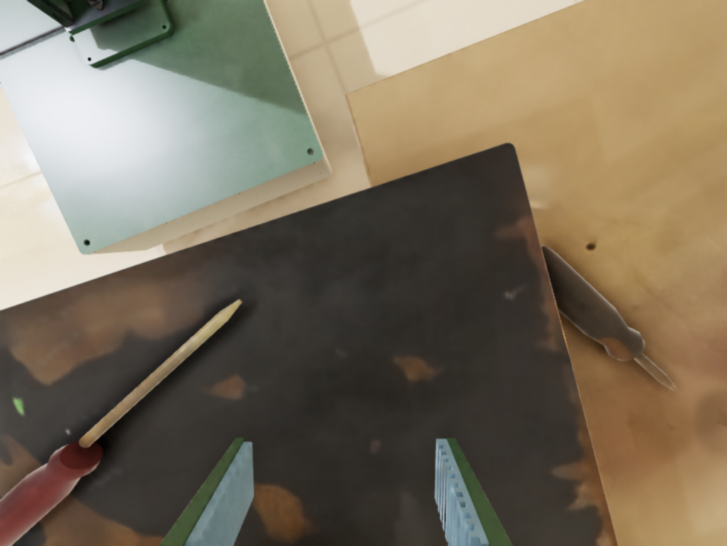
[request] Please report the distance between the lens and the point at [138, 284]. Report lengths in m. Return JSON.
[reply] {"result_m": 0.187}
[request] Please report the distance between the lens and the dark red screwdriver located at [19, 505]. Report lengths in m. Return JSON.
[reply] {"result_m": 0.174}
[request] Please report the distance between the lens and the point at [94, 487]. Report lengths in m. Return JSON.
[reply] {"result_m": 0.200}
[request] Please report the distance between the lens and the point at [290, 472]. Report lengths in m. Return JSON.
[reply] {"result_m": 0.198}
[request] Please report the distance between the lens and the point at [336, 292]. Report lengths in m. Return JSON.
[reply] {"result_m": 0.188}
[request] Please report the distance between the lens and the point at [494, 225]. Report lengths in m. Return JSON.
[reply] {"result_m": 0.184}
